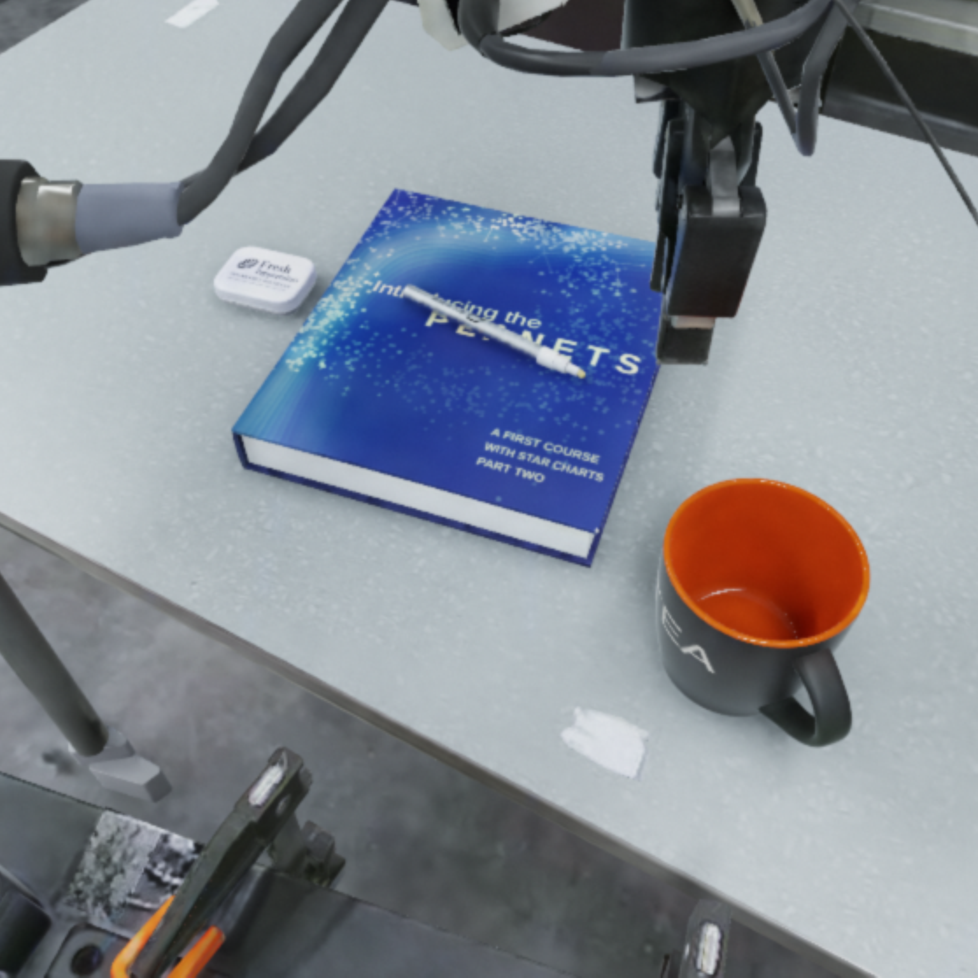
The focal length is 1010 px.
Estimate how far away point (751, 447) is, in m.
0.588
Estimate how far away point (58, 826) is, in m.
0.443
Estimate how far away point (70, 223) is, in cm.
16.6
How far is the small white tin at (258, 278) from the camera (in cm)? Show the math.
Real span ≈ 6.2 cm
Edges: (221, 269), (310, 291)
Apparent span = √((310 − 221)² + (291 − 269)²) = 92 px
Depth = focal length × real span ÷ apparent span = 1010 × 6.2 ÷ 92 = 68.1 cm
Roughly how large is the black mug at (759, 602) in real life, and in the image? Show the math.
Real span ≈ 11.1 cm
Edges: (745, 716), (776, 480)
Apparent span = √((776 − 745)² + (716 − 480)²) = 238 px
